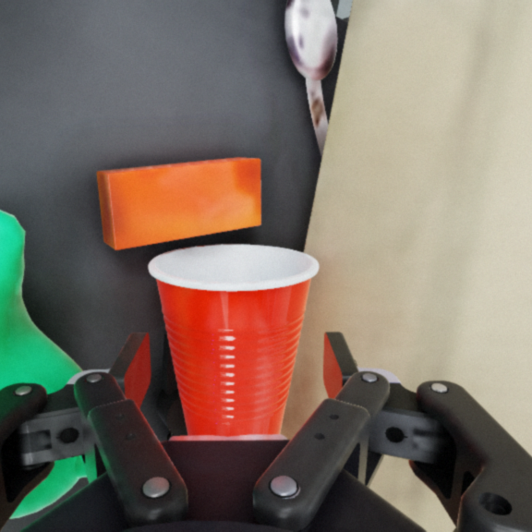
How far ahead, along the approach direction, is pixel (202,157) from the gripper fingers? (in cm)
Looks like 6.2 cm.
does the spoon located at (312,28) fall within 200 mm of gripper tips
yes
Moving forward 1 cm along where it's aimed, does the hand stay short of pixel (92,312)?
yes
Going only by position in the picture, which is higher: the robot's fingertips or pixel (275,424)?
The robot's fingertips are higher in the picture.
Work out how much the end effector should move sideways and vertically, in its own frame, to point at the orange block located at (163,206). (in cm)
To line the gripper up with the orange block located at (163,206) in its own frame, it should move 3.3 cm left and 5.4 cm up.
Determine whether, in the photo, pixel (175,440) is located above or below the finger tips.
Pixel (175,440) appears below the finger tips in the photo.
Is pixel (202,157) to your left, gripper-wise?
yes
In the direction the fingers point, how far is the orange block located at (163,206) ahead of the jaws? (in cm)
The orange block located at (163,206) is 2.9 cm ahead.
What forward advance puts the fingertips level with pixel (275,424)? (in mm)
Roughly 11 mm.
